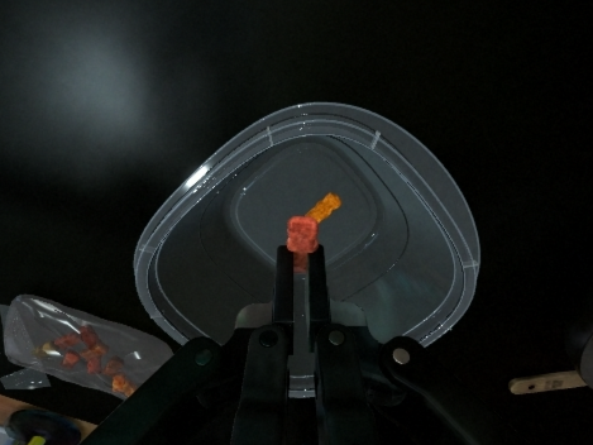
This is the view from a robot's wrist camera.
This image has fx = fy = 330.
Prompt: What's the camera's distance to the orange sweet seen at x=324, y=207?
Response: 23.3 centimeters

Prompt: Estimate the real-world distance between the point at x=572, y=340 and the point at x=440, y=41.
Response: 23.2 centimeters

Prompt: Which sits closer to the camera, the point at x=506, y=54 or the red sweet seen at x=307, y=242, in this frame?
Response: The red sweet seen at x=307, y=242

